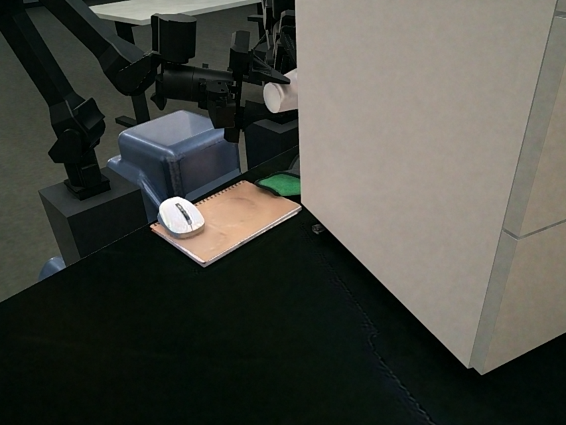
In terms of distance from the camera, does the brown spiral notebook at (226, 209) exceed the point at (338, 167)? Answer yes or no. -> Yes.
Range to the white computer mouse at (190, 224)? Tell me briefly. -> 0.734 m, roughly.
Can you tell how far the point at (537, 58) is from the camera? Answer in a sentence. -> The point at (537, 58) sits about 0.309 m away.
